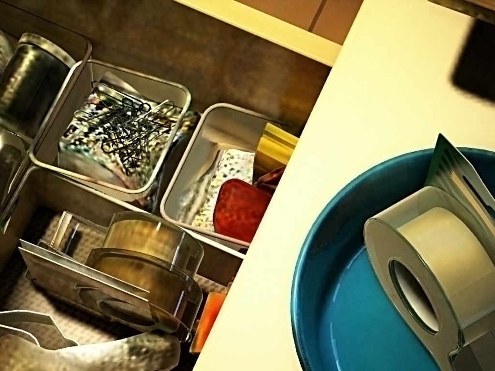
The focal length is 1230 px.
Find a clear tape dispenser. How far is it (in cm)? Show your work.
Pixel: (151, 295)
Opposite edges: (27, 266), (198, 308)
Size in pixels = sqrt((198 - 27)**2 + (308 - 266)**2) = 176 px
Real size ~ 9.2 cm
Distance from the camera = focal length * real size / size in pixels = 1230 * 9.2 / 176 = 64.3 cm
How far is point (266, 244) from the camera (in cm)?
47.3
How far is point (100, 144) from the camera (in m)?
0.658
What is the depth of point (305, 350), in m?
0.418
